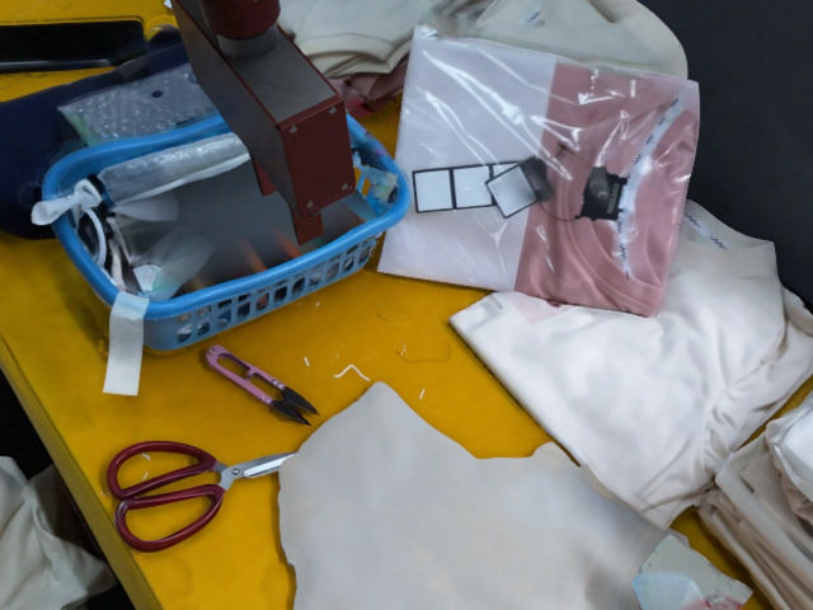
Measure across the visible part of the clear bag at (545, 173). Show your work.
Real span ≈ 27.9 cm
Edges: (396, 147), (685, 199)
Span in pixels = √((685 - 396)² + (199 - 147)²) = 294 px
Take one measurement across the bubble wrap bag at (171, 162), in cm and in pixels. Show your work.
Real span ≈ 3.4 cm
Edges: (167, 148), (179, 185)
Span in pixels = √((179 - 167)² + (185 - 148)²) = 39 px
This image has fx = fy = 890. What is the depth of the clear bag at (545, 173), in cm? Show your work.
Distance from the camera = focal length · real span / span in pixels = 890 · 27.9 / 294 = 84.5 cm
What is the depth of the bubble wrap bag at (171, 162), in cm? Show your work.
Distance from the camera = focal length · real span / span in pixels = 890 · 3.4 / 39 = 77.6 cm
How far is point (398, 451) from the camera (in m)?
0.737
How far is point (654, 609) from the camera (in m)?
0.645
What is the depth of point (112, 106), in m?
0.863
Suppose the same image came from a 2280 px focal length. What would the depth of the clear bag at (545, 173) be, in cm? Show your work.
Distance from the camera = focal length · real span / span in pixels = 2280 · 27.9 / 294 = 216.4 cm
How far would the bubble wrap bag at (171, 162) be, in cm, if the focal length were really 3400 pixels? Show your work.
Distance from the camera = focal length · real span / span in pixels = 3400 · 3.4 / 39 = 296.4 cm
